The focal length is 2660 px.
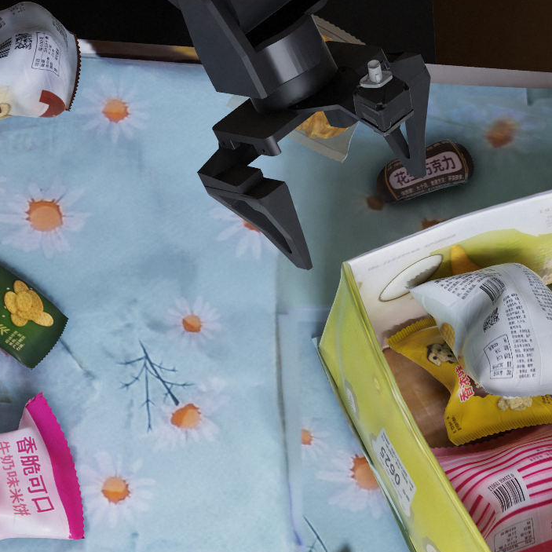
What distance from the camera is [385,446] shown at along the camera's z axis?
5.877ft

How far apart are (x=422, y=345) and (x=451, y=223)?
0.316ft

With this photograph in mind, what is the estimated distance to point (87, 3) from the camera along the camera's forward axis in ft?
8.45

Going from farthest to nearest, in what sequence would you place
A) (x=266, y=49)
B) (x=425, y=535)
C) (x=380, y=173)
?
(x=380, y=173)
(x=425, y=535)
(x=266, y=49)

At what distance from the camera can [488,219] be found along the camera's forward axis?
6.007 ft

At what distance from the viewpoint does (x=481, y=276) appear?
71.56 inches

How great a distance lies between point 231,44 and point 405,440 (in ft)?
1.04

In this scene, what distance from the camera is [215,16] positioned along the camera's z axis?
1588 millimetres

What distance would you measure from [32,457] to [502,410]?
32.5 cm

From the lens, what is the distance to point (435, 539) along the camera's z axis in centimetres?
176.4

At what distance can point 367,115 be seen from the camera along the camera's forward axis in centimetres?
157.4

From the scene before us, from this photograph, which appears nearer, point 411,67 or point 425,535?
point 411,67

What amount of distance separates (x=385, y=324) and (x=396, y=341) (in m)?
0.02

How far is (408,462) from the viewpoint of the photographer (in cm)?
176.4

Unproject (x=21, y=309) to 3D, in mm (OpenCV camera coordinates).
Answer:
(-177, 24, 1856)

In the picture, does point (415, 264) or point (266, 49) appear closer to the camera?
point (266, 49)

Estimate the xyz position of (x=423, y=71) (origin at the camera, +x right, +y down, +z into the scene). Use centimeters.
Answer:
(9.2, -12.8, 166.1)
